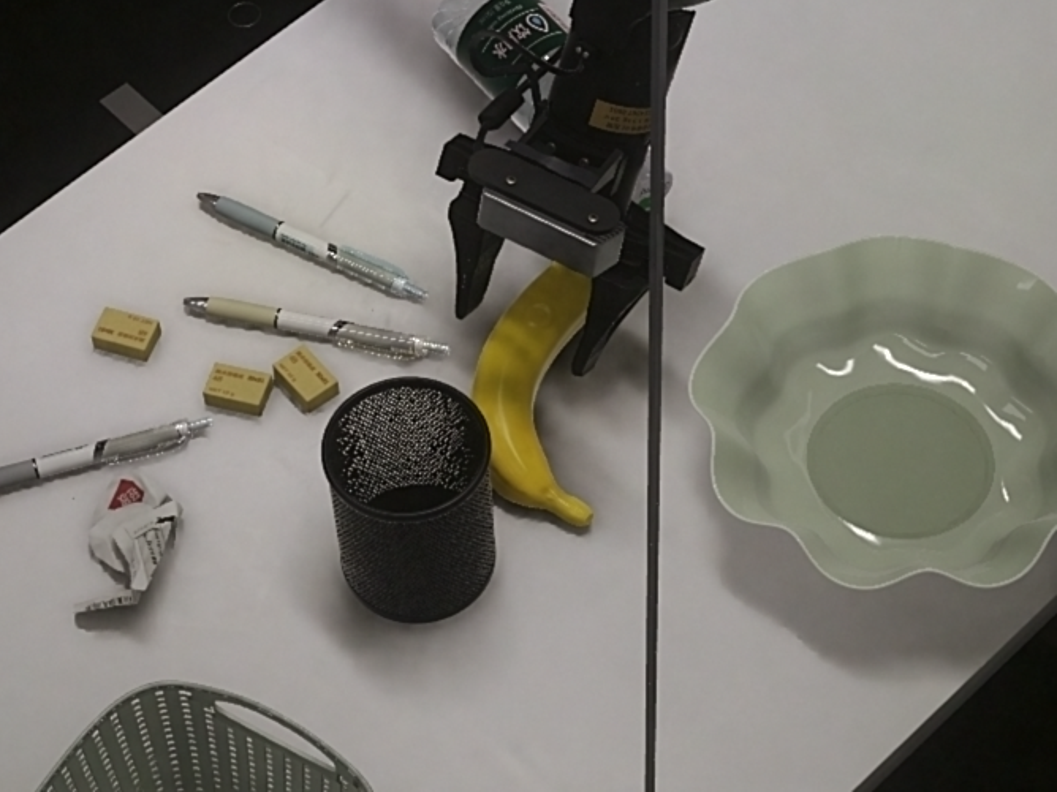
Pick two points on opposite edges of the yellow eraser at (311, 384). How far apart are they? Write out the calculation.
Real size ≈ 3.4 cm
Edge pixels: (285, 355), (327, 402)
Apparent size = √((327 − 285)² + (402 − 355)²) = 63 px
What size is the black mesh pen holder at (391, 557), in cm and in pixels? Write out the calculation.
Real size ≈ 13.0 cm
Edge pixels: (403, 376), (414, 624)
Apparent size = √((414 − 403)² + (624 − 376)²) = 248 px
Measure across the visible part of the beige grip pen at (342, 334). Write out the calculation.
Real size ≈ 14.9 cm
Edge pixels: (183, 304), (447, 354)
Apparent size = √((447 − 183)² + (354 − 304)²) = 269 px
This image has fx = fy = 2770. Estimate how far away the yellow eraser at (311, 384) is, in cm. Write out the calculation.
Depth = focal length × real size ÷ apparent size = 2770 × 3.4 ÷ 63 = 149.5 cm
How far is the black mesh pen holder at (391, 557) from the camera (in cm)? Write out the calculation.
Depth = focal length × real size ÷ apparent size = 2770 × 13.0 ÷ 248 = 145.2 cm
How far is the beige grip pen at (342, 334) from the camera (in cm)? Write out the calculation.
Depth = focal length × real size ÷ apparent size = 2770 × 14.9 ÷ 269 = 153.4 cm
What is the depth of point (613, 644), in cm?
139.0
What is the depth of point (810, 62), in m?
1.609
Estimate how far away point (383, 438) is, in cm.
147.0
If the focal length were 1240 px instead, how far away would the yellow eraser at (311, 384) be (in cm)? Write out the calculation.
Depth = focal length × real size ÷ apparent size = 1240 × 3.4 ÷ 63 = 66.9 cm
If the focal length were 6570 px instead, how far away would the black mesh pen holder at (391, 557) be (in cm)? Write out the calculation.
Depth = focal length × real size ÷ apparent size = 6570 × 13.0 ÷ 248 = 344.4 cm
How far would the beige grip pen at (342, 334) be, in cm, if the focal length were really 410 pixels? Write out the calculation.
Depth = focal length × real size ÷ apparent size = 410 × 14.9 ÷ 269 = 22.7 cm
